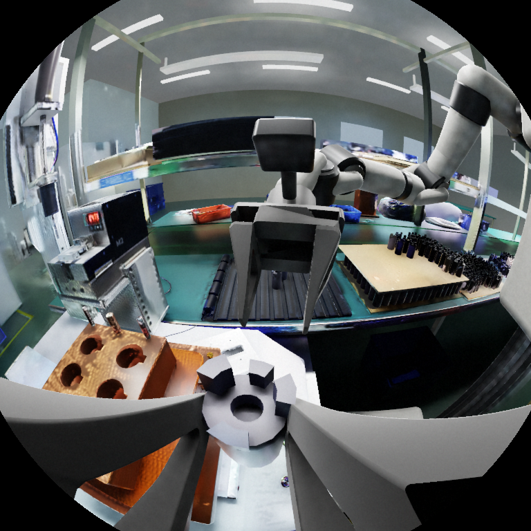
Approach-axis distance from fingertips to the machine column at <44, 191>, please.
Approx. 94 mm
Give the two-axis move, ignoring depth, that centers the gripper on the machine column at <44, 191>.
Left: 335 mm, up: 179 mm
